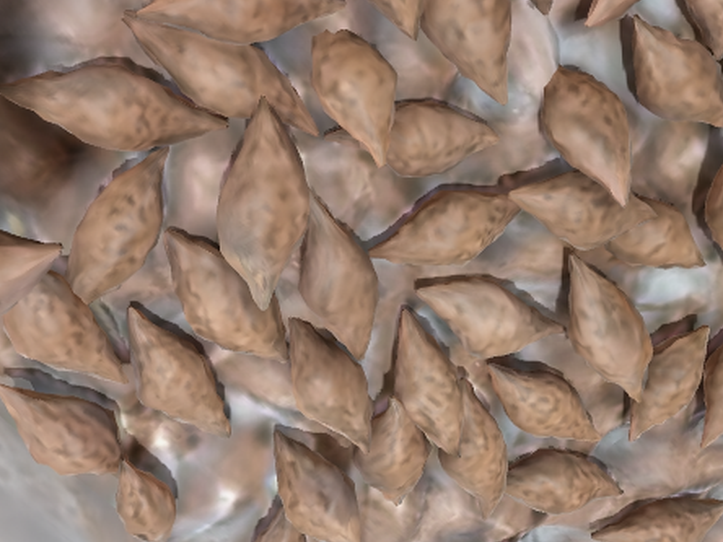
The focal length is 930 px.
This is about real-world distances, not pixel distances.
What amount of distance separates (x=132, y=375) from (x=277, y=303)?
55mm

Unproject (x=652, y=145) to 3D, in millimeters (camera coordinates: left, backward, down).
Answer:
(-96, -310, -41)

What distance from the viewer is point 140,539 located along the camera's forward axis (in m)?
0.313

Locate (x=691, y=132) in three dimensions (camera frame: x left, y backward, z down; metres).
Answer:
(-0.109, -0.311, -0.046)

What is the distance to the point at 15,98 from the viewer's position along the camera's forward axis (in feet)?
0.817

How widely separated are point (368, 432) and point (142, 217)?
10.9 cm

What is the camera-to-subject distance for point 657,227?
0.308 metres

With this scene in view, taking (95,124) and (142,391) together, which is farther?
(142,391)

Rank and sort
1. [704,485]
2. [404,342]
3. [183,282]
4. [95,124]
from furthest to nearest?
1. [704,485]
2. [404,342]
3. [183,282]
4. [95,124]

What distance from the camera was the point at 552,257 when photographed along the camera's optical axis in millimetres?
320

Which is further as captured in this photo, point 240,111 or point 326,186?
point 326,186

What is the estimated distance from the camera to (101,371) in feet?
0.915

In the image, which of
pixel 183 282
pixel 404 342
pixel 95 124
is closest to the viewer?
pixel 95 124

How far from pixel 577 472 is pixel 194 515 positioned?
0.462 ft

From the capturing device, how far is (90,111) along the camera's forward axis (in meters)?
0.248

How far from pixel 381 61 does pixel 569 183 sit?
7.0 centimetres

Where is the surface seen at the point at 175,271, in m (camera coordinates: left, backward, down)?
(0.057, -0.283, 0.000)

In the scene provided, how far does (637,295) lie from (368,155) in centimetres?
11.7

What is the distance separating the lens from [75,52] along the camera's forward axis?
260mm

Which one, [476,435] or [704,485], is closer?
[476,435]

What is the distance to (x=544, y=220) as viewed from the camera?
292mm

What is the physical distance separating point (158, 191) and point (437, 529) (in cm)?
17.9

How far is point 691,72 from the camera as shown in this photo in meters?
0.281
